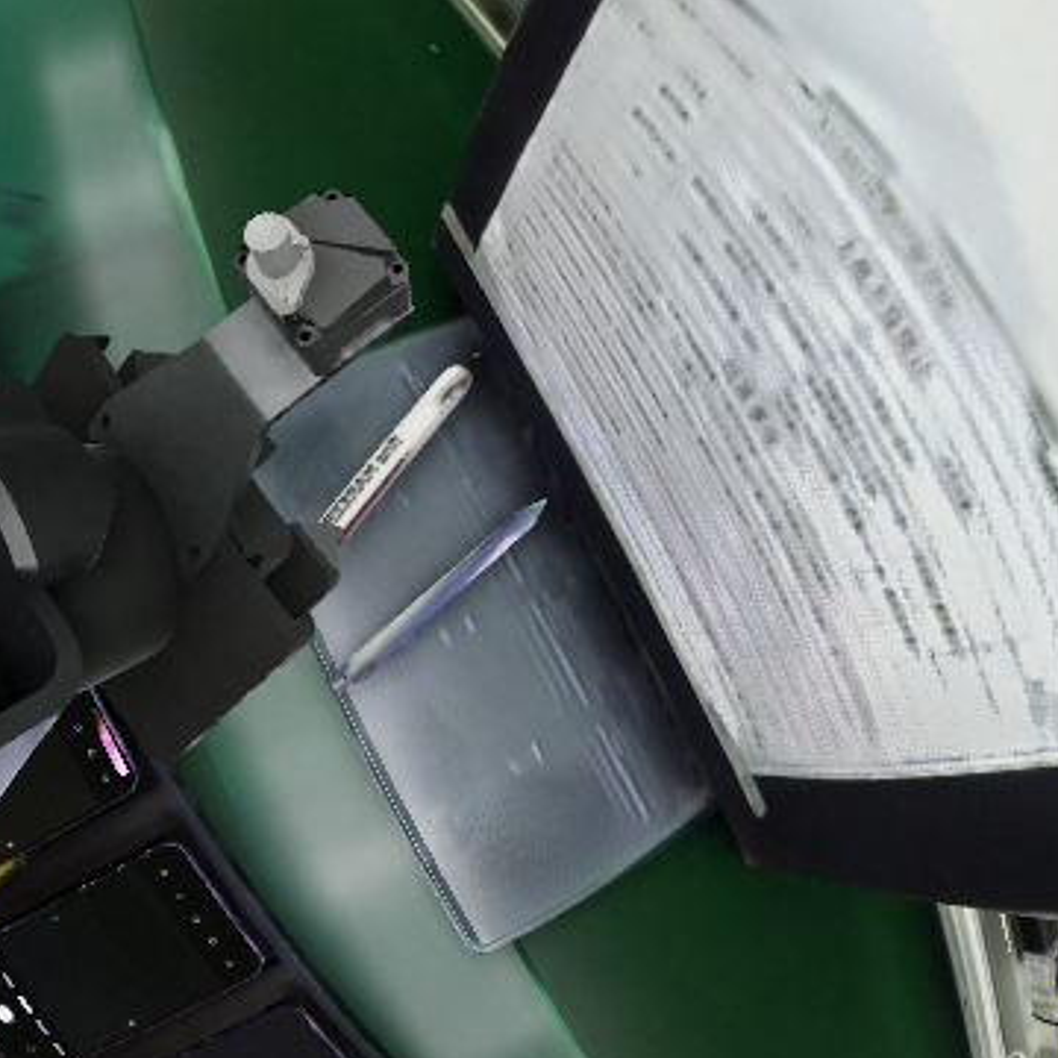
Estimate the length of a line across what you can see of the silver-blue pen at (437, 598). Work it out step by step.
Physical span ≈ 14.3 cm
Edges: (335, 688), (546, 503)
Span in the image = √((546 − 335)² + (688 − 503)²) = 281 px
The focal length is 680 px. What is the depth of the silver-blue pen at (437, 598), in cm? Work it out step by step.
Distance from the camera = focal length × physical span / span in the image = 680 × 14.3 / 281 = 34.6 cm
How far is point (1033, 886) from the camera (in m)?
0.152
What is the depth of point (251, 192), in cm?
38.4
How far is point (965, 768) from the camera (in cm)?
17.1
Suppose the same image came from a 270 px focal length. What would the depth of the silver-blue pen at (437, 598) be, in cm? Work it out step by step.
Distance from the camera = focal length × physical span / span in the image = 270 × 14.3 / 281 = 13.7 cm
